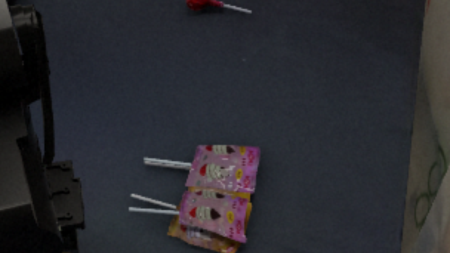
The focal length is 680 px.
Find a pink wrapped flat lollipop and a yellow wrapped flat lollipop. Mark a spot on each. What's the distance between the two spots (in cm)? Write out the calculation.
Pink wrapped flat lollipop: at (230, 212), depth ~ 60.8 cm
Yellow wrapped flat lollipop: at (184, 233), depth ~ 60.8 cm
Difference in the image plane ~ 4.5 cm
Depth difference = 60.8 - 60.8 = 0.0 cm
Distance = sqrt(difference in the image plane**2 + depth difference**2) = sqrt(4.5**2 + 0.0**2) = 4.5 cm
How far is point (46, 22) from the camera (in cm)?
82.8
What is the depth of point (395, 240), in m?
0.593
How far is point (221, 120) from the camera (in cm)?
70.1
